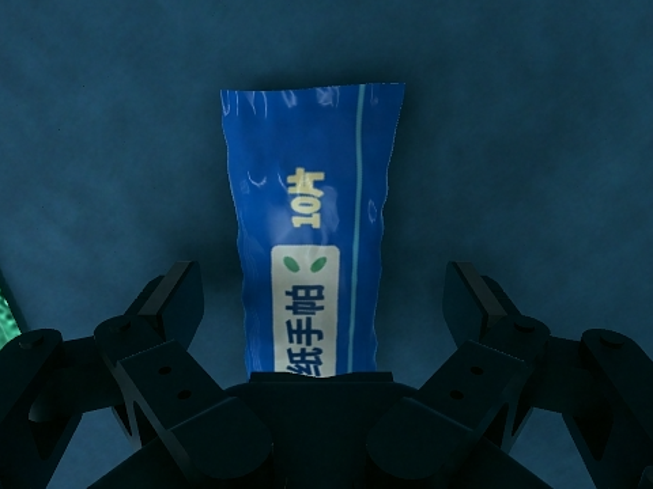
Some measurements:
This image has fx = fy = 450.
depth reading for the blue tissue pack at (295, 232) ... 129 mm
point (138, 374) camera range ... 88 mm
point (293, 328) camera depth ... 142 mm
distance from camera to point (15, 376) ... 94 mm
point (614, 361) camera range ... 99 mm
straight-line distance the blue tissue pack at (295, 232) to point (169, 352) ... 50 mm
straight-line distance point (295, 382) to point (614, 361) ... 70 mm
